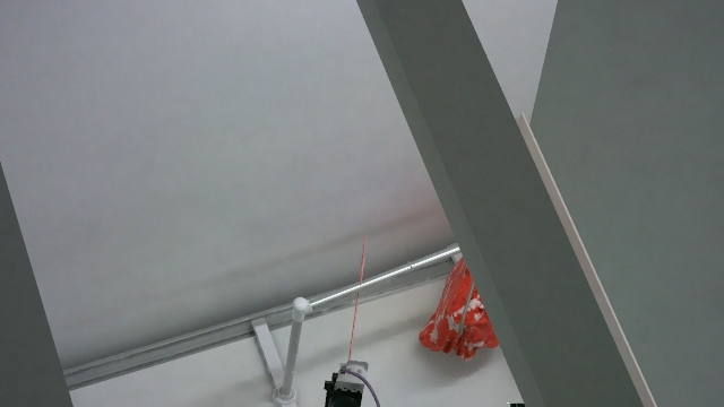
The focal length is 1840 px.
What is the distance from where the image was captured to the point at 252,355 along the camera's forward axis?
13.868ft

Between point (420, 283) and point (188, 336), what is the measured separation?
1.837 feet

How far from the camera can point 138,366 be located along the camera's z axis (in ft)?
13.883

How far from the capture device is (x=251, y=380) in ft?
13.774

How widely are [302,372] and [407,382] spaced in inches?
9.50

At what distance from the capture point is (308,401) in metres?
4.179

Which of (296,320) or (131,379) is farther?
(131,379)

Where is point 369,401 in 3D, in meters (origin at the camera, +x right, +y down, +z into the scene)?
(0.017, 0.450, 4.184)

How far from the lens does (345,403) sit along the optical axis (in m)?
3.631

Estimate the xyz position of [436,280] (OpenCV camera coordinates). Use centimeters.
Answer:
(17.5, 18.3, 435.0)

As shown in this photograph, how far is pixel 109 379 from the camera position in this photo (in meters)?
4.205

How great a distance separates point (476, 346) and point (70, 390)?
3.061ft

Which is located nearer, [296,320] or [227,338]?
[296,320]

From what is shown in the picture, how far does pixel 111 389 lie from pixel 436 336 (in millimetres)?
750

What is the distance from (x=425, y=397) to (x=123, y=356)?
0.699 meters

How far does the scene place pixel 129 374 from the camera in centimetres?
419.5

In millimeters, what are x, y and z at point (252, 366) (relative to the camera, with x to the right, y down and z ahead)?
(-249, 374, 4214)

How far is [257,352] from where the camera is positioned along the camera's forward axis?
4231mm

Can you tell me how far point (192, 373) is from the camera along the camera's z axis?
4201 millimetres

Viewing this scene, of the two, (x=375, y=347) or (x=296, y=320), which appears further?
(x=375, y=347)

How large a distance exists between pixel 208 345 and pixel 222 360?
0.063 metres
